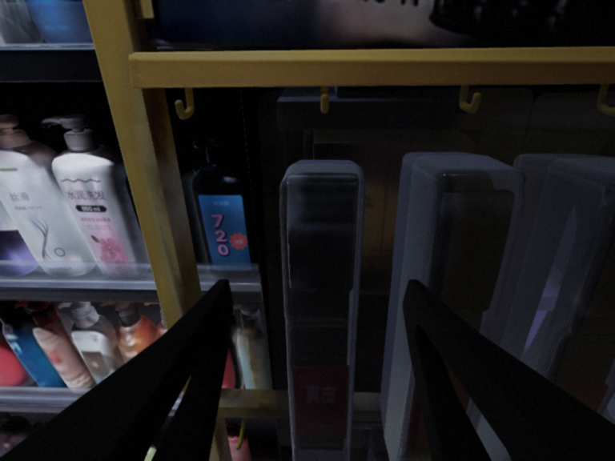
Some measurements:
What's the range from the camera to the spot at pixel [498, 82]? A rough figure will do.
19 cm

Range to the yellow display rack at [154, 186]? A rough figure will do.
23 cm

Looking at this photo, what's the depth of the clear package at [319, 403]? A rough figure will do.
23 cm

